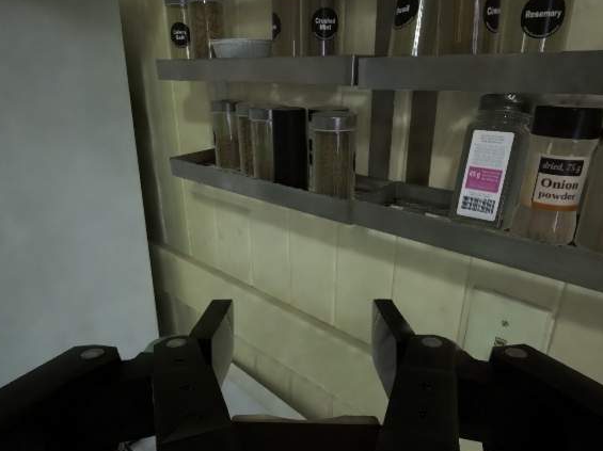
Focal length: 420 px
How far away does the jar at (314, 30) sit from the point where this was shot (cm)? Looks like 40.8 centimeters.
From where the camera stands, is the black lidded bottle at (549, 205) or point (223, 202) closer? The nearer one is the black lidded bottle at (549, 205).
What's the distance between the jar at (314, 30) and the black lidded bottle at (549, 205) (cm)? My estimate is 26.4 centimeters.
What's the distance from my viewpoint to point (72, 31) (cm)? It's about 57.5 centimeters away.
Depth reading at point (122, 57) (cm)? Somewhere near 63.3 centimeters.
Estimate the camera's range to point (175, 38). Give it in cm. The depth is 51.7 centimeters.
